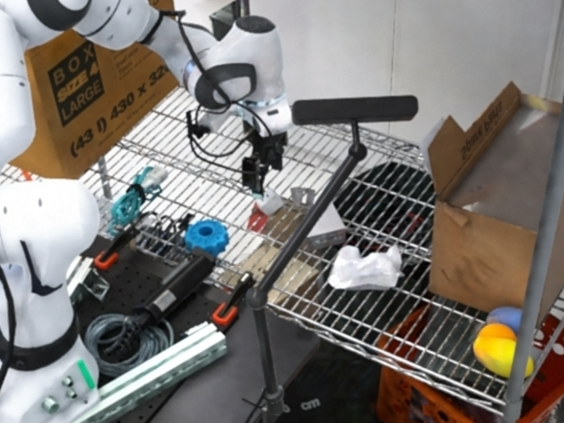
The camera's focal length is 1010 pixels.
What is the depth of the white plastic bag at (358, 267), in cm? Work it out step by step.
Real span ~ 12.0 cm
Opposite edges: (331, 268), (400, 267)
Apparent span = sqrt((400 - 331)**2 + (268 - 267)**2) = 69 px
Distance = focal length * real span / apparent span = 1010 * 12.0 / 69 = 175.7 cm
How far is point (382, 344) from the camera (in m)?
1.877
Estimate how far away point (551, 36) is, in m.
2.434
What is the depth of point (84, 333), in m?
1.746
